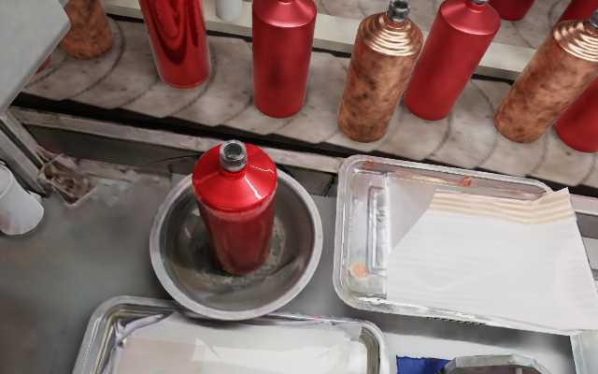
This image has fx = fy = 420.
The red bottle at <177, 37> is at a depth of 0.557 meters.
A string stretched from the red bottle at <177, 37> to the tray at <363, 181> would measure 0.317 meters.
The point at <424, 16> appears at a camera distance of 0.789 meters.
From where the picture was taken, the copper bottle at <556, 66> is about 0.525 meters away.
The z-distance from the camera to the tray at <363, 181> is 0.568 meters.
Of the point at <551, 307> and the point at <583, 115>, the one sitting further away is the point at <583, 115>.
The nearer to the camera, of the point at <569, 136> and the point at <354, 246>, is the point at <354, 246>.
